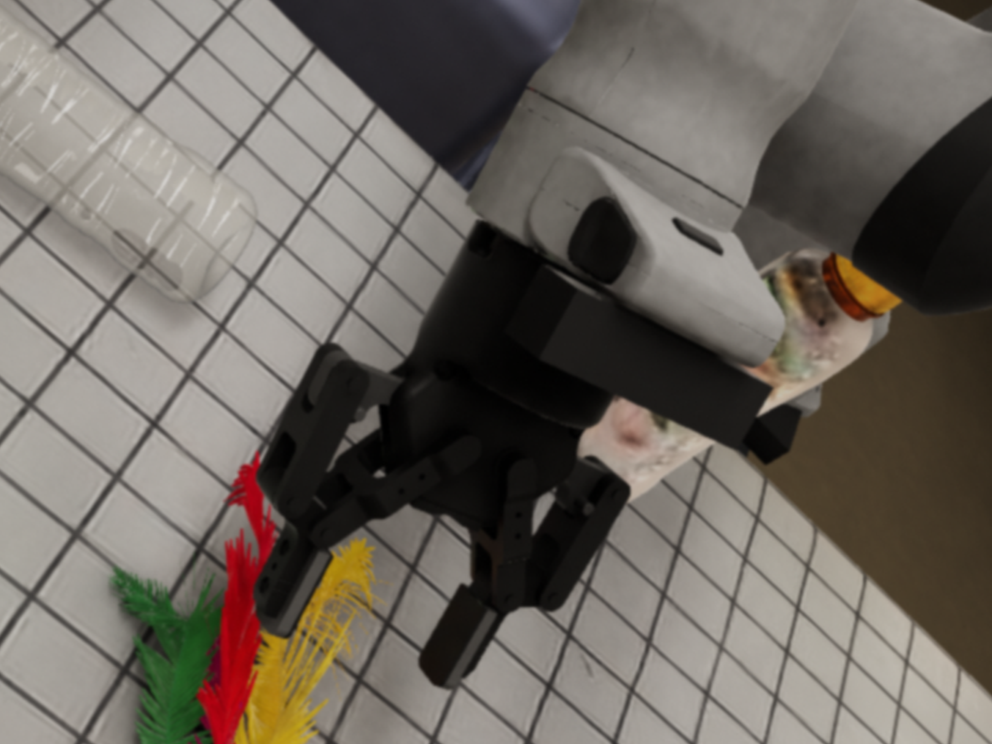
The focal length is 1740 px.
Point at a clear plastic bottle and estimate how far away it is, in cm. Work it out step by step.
Pixel: (131, 206)
Edge pixels: (1, 174), (78, 67)
Size in the image = sqrt((78 - 1)**2 + (174 - 67)**2) = 132 px
Physical size ~ 5.7 cm
Depth = focal length * physical size / size in the image = 1740 * 5.7 / 132 = 75.1 cm
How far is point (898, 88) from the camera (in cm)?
61.6
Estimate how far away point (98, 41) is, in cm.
85.8
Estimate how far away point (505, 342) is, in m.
0.60
